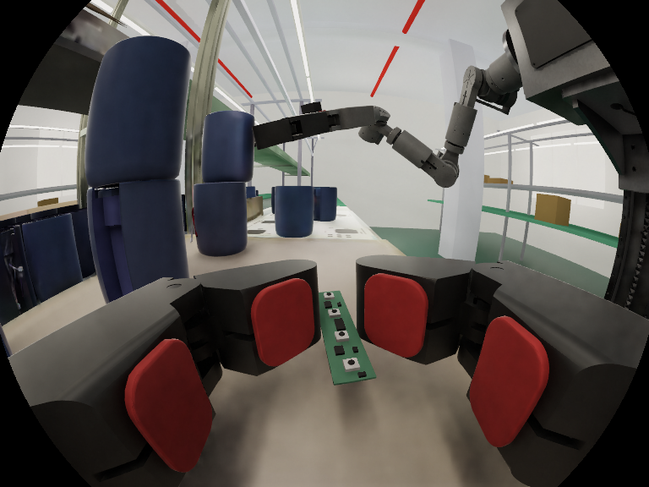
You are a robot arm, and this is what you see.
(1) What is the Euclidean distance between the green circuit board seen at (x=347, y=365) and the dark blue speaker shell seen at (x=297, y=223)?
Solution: 16.8 inches
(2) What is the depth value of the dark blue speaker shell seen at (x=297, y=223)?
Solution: 19.4 inches
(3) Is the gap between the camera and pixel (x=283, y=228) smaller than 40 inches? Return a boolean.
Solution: True
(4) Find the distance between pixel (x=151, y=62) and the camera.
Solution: 3.7 inches
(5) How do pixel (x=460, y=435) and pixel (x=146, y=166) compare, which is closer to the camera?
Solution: Pixel (x=460, y=435)
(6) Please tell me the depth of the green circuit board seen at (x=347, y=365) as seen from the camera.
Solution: 3.3 inches
